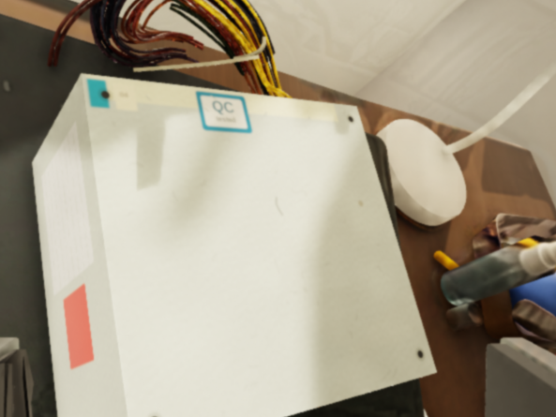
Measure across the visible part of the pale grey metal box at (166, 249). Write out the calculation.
Actual size ~ 17.4 cm
Edge pixels: (44, 285), (381, 187)
Size in the image = sqrt((381 - 44)**2 + (285 - 187)**2) = 351 px
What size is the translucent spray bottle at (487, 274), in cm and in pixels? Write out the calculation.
Actual size ~ 9.2 cm
Edge pixels: (442, 290), (547, 253)
Size in the image = sqrt((547 - 442)**2 + (290 - 253)**2) = 111 px
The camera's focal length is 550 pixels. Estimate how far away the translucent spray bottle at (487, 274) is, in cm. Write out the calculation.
Depth = focal length * actual size / size in the image = 550 * 9.2 / 111 = 45.6 cm
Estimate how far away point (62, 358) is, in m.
0.246
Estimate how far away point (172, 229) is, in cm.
21.8
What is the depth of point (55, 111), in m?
0.313
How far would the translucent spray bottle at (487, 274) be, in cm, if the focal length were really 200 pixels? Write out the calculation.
Depth = focal length * actual size / size in the image = 200 * 9.2 / 111 = 16.6 cm
